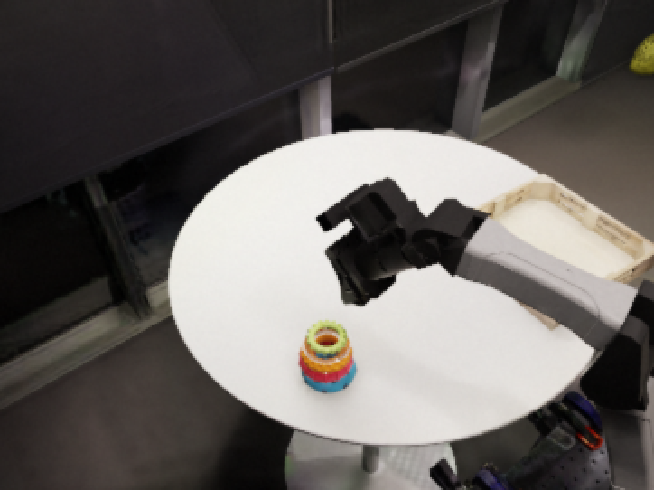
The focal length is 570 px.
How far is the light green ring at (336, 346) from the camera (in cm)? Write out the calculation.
Physical size ≈ 6.4 cm
Edges: (307, 338), (346, 338)
Apparent size = 346 - 307 = 39 px
Depth = focal length * physical size / apparent size = 570 * 6.4 / 39 = 93.5 cm
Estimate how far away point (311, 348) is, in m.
0.92
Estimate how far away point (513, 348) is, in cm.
102.5
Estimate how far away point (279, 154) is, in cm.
147.3
